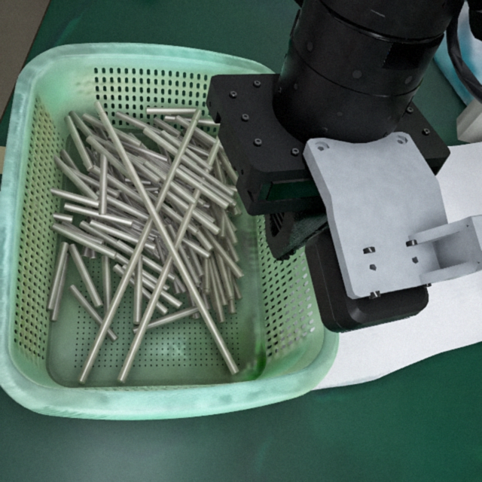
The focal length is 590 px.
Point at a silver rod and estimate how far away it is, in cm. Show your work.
Pixel: (138, 334)
Edges: (120, 382), (171, 256)
Size in the image = √((171 − 120)² + (382 − 256)²) = 136 px
Physical size ≈ 10.2 cm
Distance = focal length × physical size ÷ size in the image = 590 × 10.2 ÷ 136 = 44.2 cm
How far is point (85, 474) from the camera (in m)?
0.407
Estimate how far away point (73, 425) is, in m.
0.419
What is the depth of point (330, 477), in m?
0.442
